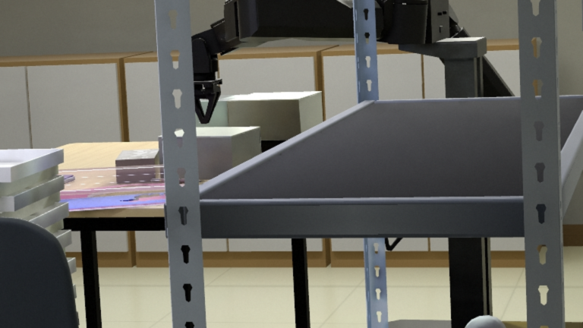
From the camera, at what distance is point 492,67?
393.2 centimetres

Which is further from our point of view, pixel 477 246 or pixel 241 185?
pixel 477 246

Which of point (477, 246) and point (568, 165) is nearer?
point (568, 165)

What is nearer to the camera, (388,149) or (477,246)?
(388,149)

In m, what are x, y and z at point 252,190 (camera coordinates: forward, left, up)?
(1.748, 0.044, -0.030)

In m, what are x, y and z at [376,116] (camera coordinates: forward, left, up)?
(2.508, -0.137, 0.077)

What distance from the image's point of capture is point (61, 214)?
3.040 m

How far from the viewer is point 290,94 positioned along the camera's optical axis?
4008mm

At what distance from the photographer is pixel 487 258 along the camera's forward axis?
379.4 cm

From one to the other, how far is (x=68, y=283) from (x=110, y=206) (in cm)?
54.9

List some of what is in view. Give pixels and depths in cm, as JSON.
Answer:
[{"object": "blue glitter sheet", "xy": [86, 203], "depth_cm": 336.2}, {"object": "white tray", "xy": [33, 162], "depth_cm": 290.7}]

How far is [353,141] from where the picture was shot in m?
2.177

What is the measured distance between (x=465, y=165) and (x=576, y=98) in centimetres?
83.0

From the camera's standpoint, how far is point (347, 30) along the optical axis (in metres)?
3.424

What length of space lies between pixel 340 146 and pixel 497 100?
2.054 ft

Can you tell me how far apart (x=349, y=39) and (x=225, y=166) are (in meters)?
0.444

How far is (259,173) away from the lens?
1892 mm

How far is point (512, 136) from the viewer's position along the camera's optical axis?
2149mm
